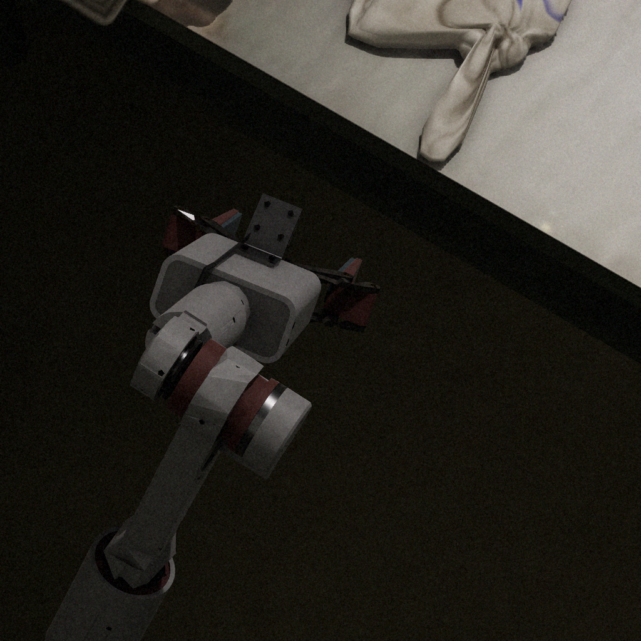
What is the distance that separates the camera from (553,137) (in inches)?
74.71

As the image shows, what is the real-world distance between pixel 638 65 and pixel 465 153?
0.477ft

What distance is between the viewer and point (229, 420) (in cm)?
141.8

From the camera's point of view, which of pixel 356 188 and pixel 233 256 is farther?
pixel 356 188

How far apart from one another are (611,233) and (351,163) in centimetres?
72.2

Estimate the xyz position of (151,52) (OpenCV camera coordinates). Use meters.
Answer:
(-0.169, -0.269, 2.607)

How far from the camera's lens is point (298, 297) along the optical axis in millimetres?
1566

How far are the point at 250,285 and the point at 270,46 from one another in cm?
41.1

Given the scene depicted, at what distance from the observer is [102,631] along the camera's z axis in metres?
1.554

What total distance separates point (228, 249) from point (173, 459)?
19.8cm

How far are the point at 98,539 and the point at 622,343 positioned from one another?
1057 millimetres

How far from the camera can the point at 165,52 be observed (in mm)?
2607

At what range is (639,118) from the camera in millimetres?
1901

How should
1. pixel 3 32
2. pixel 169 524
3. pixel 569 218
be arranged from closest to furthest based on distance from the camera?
pixel 169 524 < pixel 569 218 < pixel 3 32

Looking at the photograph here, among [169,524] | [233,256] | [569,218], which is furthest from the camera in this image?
[569,218]

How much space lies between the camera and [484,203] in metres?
1.892

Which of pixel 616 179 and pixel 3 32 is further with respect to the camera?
pixel 3 32

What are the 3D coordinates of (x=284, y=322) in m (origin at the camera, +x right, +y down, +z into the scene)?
(-0.022, 0.001, 1.554)

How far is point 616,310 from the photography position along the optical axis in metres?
2.518

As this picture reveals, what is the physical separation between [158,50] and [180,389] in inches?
48.52

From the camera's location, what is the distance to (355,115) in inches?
75.00

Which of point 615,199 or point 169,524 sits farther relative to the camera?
point 615,199

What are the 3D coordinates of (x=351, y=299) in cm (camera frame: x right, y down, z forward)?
(2.0, -1.3, 166.2)
